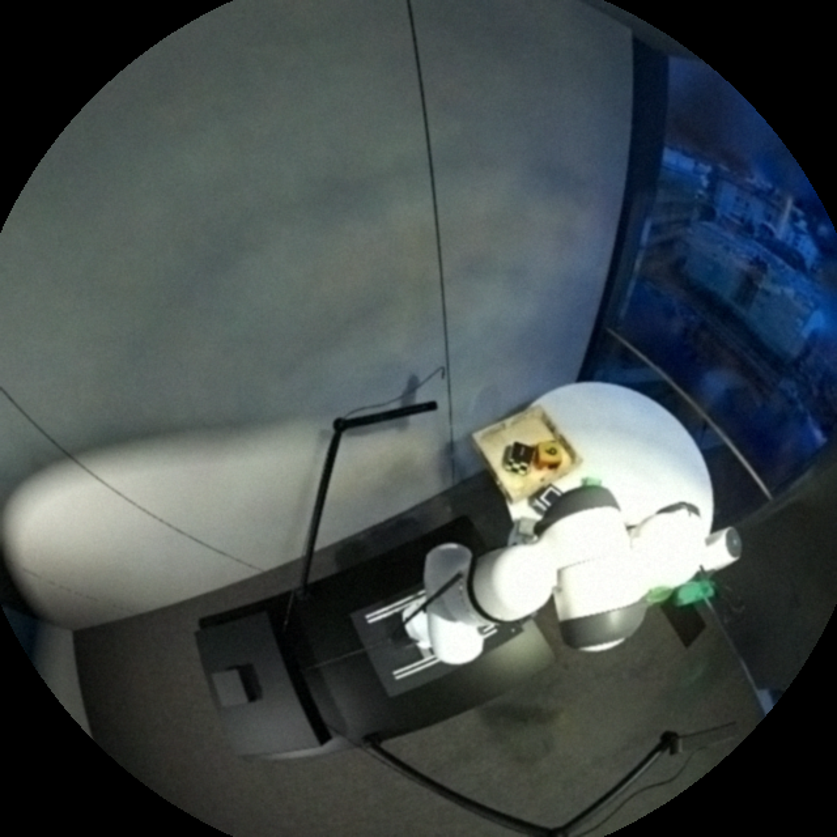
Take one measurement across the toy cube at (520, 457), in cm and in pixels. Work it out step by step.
Actual size ~ 11.7 cm
Edges: (514, 477), (525, 444)
Size in pixels = sqrt((525 - 514)**2 + (477 - 444)**2) = 35 px
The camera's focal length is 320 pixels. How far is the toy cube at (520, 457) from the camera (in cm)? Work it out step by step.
Depth = focal length * actual size / size in pixels = 320 * 11.7 / 35 = 107.0 cm
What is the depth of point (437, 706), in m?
0.656
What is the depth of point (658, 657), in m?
1.182
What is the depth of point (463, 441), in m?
1.783
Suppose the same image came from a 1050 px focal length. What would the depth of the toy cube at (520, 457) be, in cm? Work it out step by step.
Depth = focal length * actual size / size in pixels = 1050 * 11.7 / 35 = 351.0 cm
